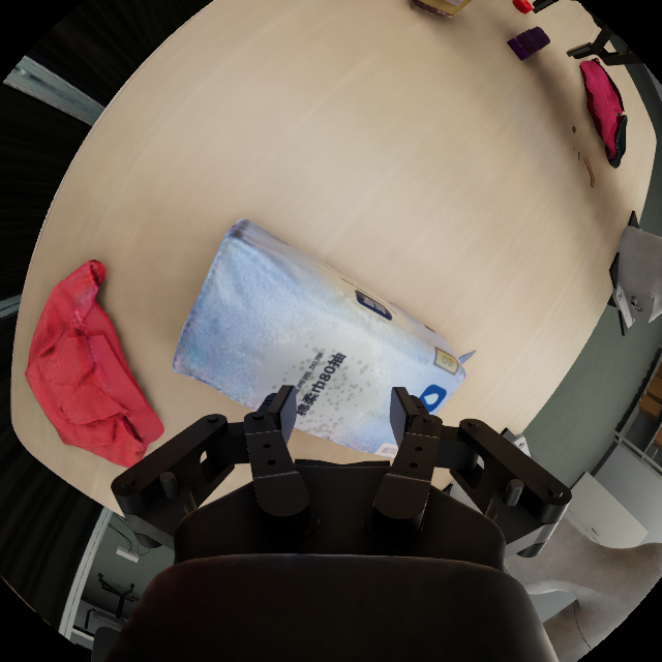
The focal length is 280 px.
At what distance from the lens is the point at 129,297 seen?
0.214 metres

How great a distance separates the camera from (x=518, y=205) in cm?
24.9

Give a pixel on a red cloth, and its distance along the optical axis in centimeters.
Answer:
[65,364], 18.6 centimeters

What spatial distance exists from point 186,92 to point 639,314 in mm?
776

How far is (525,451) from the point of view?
0.390 metres

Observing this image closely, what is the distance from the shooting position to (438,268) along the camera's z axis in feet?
0.845

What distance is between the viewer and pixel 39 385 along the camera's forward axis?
0.191m

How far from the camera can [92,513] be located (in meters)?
0.297

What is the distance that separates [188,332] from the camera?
16.8 centimetres

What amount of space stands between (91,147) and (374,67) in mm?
275

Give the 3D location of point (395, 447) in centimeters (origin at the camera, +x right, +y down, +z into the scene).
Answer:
(5.7, 10.2, 23.1)

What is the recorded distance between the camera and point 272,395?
0.478ft

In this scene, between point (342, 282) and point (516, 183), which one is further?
point (516, 183)

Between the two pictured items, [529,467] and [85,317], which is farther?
[85,317]

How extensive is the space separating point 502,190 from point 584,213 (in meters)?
0.186

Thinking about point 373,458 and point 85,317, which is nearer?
point 85,317

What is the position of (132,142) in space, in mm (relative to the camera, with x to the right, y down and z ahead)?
(-175, -167, 168)

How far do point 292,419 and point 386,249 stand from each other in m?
0.170
